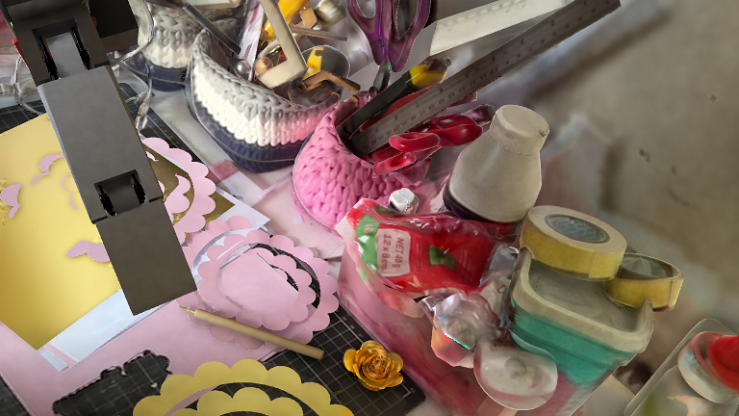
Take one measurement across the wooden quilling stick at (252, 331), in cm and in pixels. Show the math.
Physical size ~ 11.6 cm
Opposite edges: (179, 307), (323, 355)
Apparent size = sqrt((323 - 179)**2 + (355 - 307)**2) = 152 px
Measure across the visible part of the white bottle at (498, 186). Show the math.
Physical size ~ 6.5 cm
Opposite edges: (453, 166), (534, 202)
Apparent size = sqrt((534 - 453)**2 + (202 - 166)**2) = 89 px
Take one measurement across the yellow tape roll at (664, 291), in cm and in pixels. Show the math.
Physical size ~ 4.3 cm
Opposite edges: (616, 273), (678, 293)
Apparent size = sqrt((678 - 616)**2 + (293 - 273)**2) = 65 px
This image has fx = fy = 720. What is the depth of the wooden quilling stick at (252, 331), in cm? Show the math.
Depth = focal length * physical size / apparent size = 720 * 11.6 / 152 = 54.9 cm
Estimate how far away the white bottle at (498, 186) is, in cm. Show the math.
Depth = focal length * physical size / apparent size = 720 * 6.5 / 89 = 52.6 cm
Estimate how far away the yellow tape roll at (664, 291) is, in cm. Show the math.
Depth = focal length * physical size / apparent size = 720 * 4.3 / 65 = 47.6 cm
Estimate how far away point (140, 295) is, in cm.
36.2
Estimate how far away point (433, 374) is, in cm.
54.5
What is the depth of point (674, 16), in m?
0.487
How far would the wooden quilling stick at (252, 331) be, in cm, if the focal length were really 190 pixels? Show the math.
Depth = focal length * physical size / apparent size = 190 * 11.6 / 152 = 14.5 cm
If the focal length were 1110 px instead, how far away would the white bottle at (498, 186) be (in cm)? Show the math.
Depth = focal length * physical size / apparent size = 1110 * 6.5 / 89 = 81.1 cm
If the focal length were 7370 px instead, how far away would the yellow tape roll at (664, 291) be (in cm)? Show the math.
Depth = focal length * physical size / apparent size = 7370 * 4.3 / 65 = 487.6 cm
